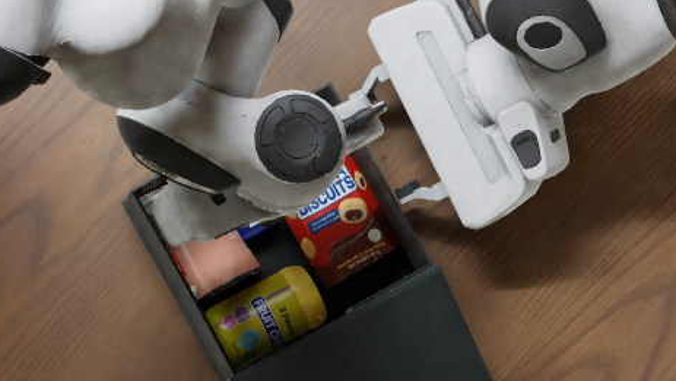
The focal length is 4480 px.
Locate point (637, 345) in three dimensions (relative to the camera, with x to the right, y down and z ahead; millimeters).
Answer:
(260, 135, 3889)

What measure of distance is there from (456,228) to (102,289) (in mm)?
311

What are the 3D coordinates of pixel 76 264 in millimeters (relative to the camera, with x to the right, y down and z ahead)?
(-224, 64, 3839)

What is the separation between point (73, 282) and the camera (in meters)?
3.84

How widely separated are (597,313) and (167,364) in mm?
378

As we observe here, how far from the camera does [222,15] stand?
11.442 feet

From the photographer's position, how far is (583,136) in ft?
12.81

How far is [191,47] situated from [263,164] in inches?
8.61

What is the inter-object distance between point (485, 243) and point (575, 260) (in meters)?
0.08

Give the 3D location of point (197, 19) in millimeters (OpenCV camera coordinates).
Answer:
(-102, -124, 3266)

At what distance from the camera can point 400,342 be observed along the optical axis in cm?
379.9

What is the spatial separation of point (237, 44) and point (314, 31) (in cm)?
40.0

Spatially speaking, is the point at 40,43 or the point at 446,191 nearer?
the point at 40,43

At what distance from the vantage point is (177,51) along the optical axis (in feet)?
10.60

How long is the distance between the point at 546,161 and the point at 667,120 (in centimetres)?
19.5

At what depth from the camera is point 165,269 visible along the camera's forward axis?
12.573 ft

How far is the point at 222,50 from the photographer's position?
3.49 meters

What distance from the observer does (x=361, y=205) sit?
382.7 cm

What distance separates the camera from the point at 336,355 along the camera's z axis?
3.78 metres

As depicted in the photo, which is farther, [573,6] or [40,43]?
[573,6]
